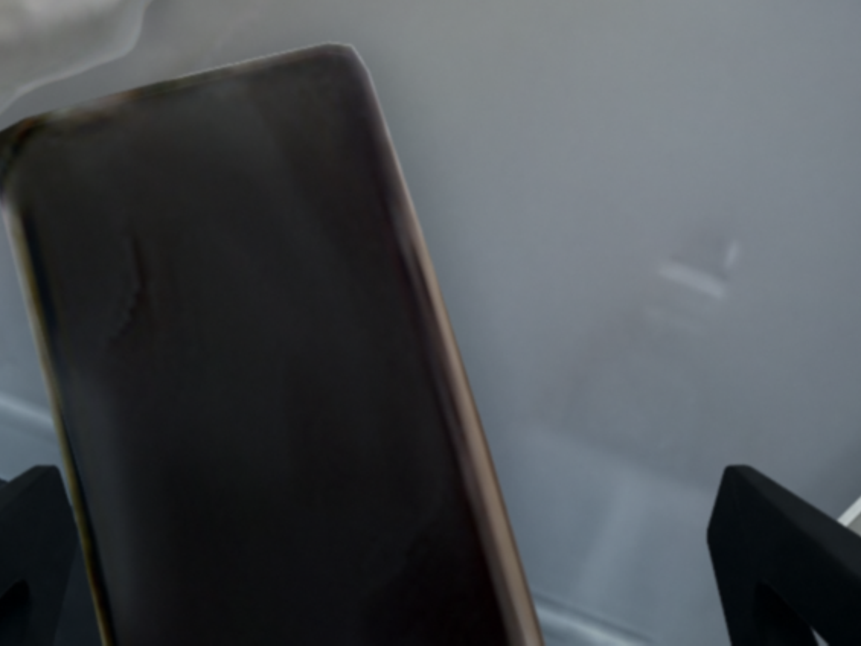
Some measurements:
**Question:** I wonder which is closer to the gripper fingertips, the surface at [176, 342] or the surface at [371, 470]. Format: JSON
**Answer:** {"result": "surface at [371, 470]"}

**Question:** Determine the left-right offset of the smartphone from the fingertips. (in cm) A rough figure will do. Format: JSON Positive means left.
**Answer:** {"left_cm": 4}

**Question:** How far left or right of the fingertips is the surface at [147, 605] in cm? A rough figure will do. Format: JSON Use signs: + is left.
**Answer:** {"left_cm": 4}

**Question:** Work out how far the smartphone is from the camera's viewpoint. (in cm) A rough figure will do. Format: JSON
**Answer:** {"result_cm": 14}

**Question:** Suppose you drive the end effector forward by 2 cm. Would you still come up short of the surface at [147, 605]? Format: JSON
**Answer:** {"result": false}

